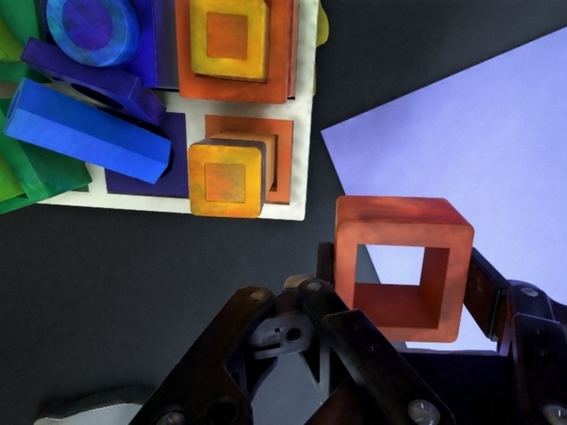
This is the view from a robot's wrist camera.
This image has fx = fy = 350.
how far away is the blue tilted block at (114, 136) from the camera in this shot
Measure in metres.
Looks like 0.205 m.
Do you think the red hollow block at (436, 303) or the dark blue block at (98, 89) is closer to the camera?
The closer one is the red hollow block.
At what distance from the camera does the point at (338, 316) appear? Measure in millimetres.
About 94 mm from the camera.
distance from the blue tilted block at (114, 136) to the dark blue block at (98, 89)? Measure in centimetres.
Around 2.7 cm, point to point.
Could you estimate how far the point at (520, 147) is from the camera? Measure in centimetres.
Estimated at 22.3 cm.
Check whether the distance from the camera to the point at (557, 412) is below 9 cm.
Yes
